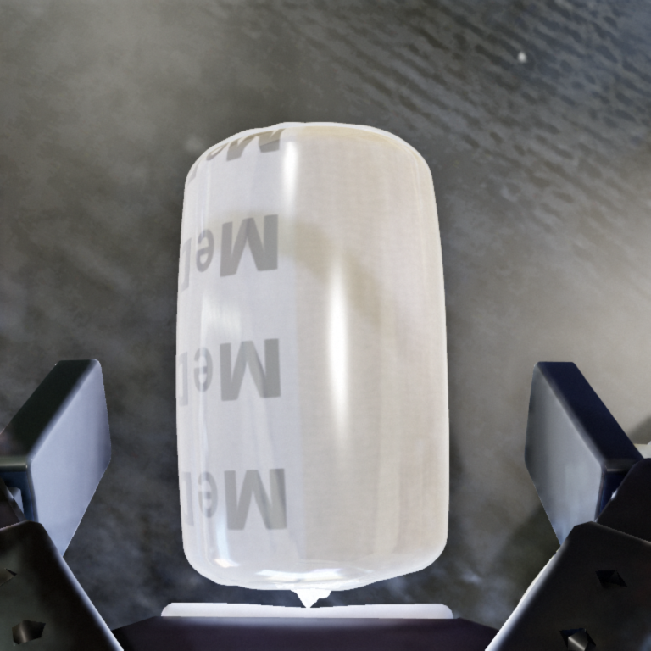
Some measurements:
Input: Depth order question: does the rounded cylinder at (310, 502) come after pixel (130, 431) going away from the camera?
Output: No.
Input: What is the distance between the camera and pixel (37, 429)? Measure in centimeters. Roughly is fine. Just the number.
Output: 11
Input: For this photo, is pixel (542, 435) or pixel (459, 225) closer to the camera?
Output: pixel (542, 435)
